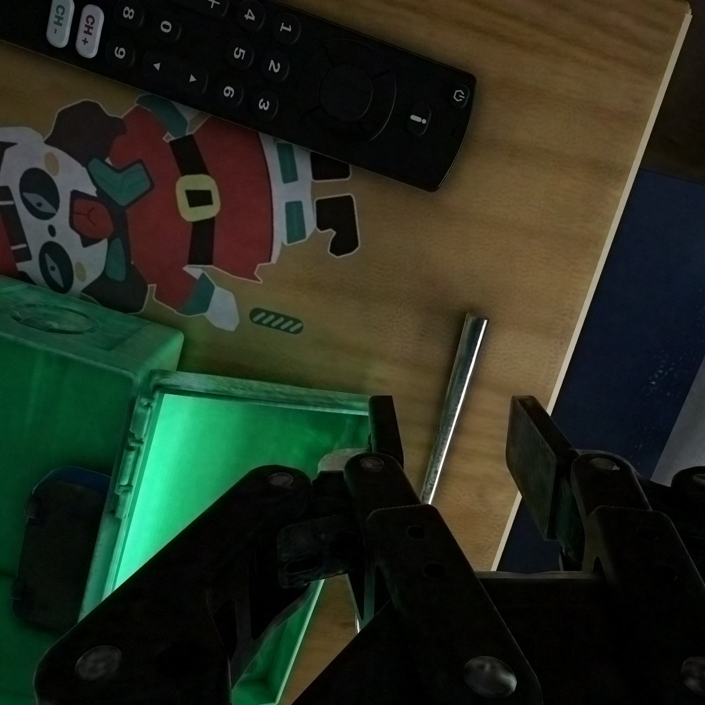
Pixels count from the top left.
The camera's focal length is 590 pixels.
How far does the camera sit from the point at (41,74)? -> The point at (41,74) sits about 19.4 centimeters away.
distance the point at (170,367) and the silver spoon @ (474,320) -> Approximately 10.9 centimeters.
From this vantage point, how far off is the silver spoon @ (474,320)? -> Estimated at 21.0 centimeters.
What's the z-distance of the point at (186,386) from the camera? -> 16.9 centimeters or so.
Which is further into the scene, the point at (684,275) or the point at (395,580)? -> Probably the point at (684,275).
